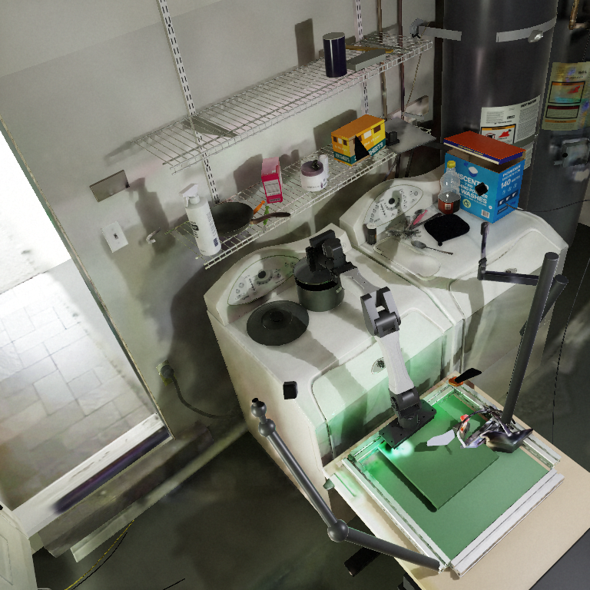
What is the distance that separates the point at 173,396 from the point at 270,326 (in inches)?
32.18

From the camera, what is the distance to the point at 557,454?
1576mm

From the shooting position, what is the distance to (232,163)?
7.039 feet

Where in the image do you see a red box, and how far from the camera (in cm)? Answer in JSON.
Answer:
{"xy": [270, 175], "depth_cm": 200.6}

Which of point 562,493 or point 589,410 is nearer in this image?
point 562,493

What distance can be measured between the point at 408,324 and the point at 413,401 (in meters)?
0.410

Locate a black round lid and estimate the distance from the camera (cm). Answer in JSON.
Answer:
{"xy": [266, 326], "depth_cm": 200.0}

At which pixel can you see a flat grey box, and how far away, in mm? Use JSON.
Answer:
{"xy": [376, 58], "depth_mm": 1981}

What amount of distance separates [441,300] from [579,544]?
0.919 metres

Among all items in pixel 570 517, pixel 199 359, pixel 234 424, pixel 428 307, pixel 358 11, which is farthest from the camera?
pixel 234 424

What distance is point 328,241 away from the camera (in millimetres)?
1775

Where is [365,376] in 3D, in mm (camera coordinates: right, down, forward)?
(248, 288, 1848)

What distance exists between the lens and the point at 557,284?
1.510m

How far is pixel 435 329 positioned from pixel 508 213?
733 mm

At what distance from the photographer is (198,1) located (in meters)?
1.763

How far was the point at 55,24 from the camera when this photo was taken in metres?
1.527

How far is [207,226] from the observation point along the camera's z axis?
1808 mm

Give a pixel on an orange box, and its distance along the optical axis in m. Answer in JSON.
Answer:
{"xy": [350, 148], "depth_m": 2.152}

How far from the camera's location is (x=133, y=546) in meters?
2.377

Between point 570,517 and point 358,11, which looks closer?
point 570,517

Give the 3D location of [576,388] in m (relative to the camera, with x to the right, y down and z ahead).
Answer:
(1.423, 0.472, 2.650)
